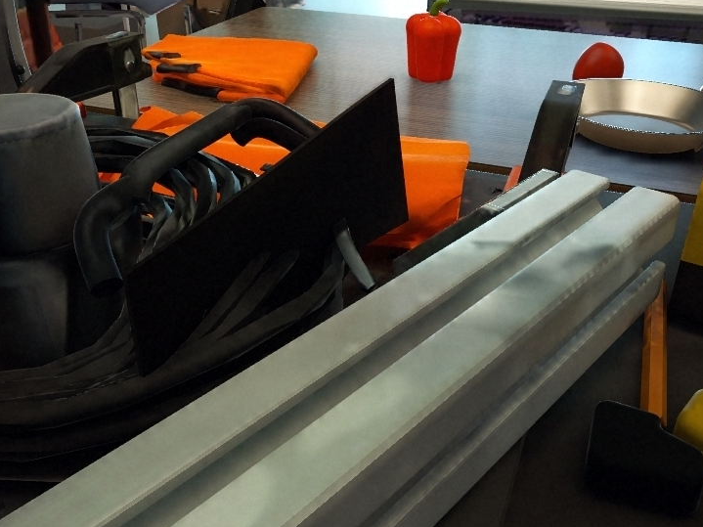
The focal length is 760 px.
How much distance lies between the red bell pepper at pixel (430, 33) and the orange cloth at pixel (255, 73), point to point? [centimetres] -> 16 cm
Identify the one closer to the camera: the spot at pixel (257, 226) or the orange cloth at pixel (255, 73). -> the spot at pixel (257, 226)
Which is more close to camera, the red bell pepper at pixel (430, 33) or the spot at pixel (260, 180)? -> the spot at pixel (260, 180)
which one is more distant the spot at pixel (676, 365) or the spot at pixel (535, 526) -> the spot at pixel (676, 365)
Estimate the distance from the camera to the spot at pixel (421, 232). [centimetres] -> 28 cm
